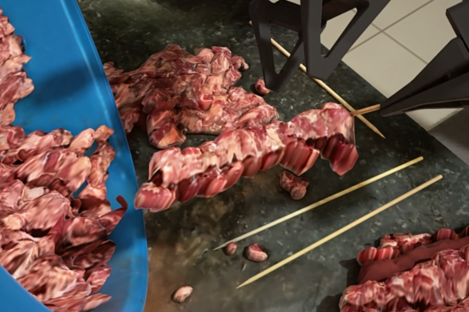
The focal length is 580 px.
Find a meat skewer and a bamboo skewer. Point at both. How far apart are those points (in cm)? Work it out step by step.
Meat skewer: pixel (335, 143), depth ≈ 45.2 cm
Bamboo skewer: pixel (351, 225), depth ≈ 57.8 cm
Difference across the image ≈ 9.6 cm
Depth difference = 57.8 − 45.2 = 12.6 cm
Straight-line distance = √(difference across the image² + depth difference²) = √(9.6² + 12.6²) = 15.8 cm
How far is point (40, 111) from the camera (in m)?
0.660
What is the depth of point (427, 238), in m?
0.545
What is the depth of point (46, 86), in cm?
65.9
